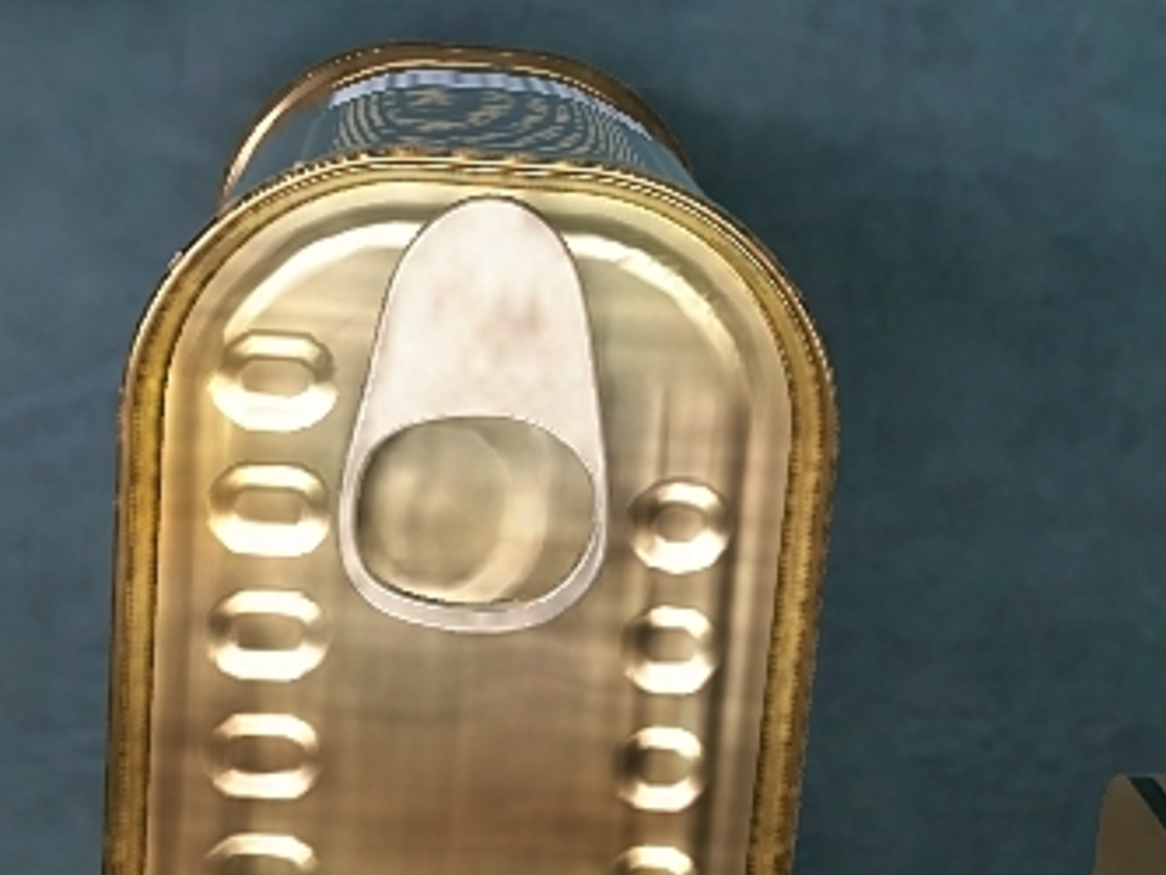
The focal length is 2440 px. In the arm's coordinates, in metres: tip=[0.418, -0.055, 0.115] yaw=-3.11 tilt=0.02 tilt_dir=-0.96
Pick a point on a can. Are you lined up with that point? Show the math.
Can: pixel (474, 288)
Going straight down, the gripper lands at: (401, 675)
Offset right in the picture: about 0.005 m
Offset up in the picture: about 0.031 m
Picture right, in the arm's axes = (cos(yaw), sin(yaw)) = (cos(-3.11), sin(-3.11)) = (-1.000, -0.032)
Picture up, in the arm's axes = (-sin(yaw), cos(yaw)) = (0.032, -1.000)
Move = offset right * picture right + offset up * picture up = 0.005 * (-1.000, -0.032) + 0.031 * (0.032, -1.000) = (-0.004, -0.031) m
New position = tip + move = (0.418, -0.055) + (-0.004, -0.031) = (0.414, -0.086) m
Distance to move = sqrt((-0.004)^2 + (-0.031)^2) = 0.031 m
Lined up (within 0.02 m)? 0.031 >= 0.02, so no
